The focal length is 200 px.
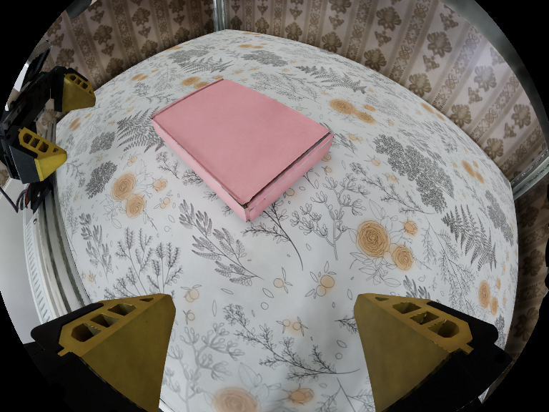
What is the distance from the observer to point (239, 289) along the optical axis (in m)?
0.15

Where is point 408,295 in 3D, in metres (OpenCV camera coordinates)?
(0.134, 0.089, 0.152)

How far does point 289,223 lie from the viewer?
0.18 metres

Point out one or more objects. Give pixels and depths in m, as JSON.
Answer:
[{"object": "pink box", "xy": [239, 146], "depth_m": 0.189}]

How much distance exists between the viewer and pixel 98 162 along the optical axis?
0.21 m

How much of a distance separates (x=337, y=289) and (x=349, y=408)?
12.3 cm

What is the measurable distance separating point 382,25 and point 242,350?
67.7 cm

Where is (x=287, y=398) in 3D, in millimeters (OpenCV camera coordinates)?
(11, 160, 109)

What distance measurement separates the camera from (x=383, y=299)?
0.08 meters

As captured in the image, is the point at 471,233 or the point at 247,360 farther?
the point at 471,233

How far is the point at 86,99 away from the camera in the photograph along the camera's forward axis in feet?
0.48

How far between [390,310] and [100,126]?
1.544ft

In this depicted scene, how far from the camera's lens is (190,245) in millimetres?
169

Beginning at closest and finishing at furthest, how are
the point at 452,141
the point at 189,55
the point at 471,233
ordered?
the point at 471,233, the point at 452,141, the point at 189,55

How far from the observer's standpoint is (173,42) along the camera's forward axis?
499 mm

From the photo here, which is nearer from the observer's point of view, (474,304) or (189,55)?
(474,304)

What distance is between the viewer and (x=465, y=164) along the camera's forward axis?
25.1 cm

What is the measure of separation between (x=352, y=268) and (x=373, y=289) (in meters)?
0.03
